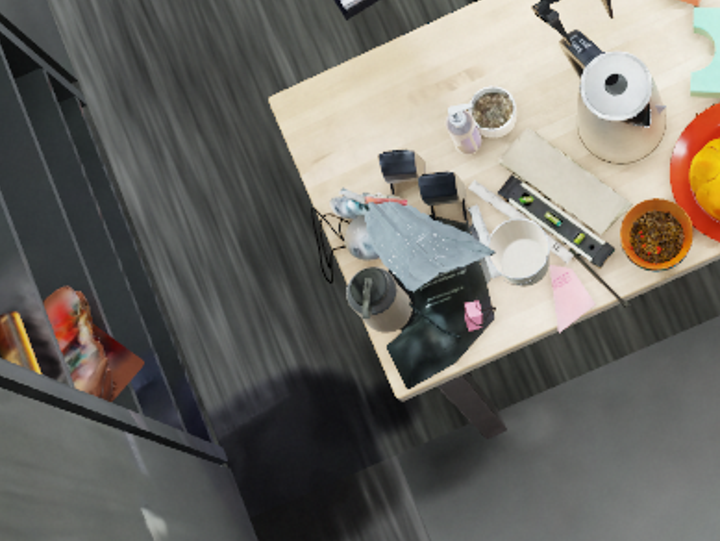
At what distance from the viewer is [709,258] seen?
11.402 ft

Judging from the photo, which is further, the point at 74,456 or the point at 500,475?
the point at 500,475

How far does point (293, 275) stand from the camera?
15.132ft

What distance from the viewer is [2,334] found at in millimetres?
3501

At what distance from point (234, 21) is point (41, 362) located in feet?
4.685

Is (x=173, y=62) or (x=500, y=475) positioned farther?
(x=173, y=62)

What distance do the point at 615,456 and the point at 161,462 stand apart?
1.045 m

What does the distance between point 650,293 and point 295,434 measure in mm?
840

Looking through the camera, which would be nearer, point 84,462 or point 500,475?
point 84,462

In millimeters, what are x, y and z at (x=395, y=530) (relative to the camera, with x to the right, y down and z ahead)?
(77, 565, 4475)

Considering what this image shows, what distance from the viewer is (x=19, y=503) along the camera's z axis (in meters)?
2.972

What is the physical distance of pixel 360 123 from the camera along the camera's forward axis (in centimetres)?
362.3

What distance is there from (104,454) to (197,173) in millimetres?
1262

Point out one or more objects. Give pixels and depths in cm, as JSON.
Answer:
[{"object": "electric kettle", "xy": [619, 110], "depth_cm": 332.3}, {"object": "beige slab", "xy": [583, 188], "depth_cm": 351.8}]

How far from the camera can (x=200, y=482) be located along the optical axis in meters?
4.202

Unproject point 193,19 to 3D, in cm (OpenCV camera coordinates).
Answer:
(-38.4, -57.9, 475.7)

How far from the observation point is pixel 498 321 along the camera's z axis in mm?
3513

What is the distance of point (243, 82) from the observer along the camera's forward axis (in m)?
4.710
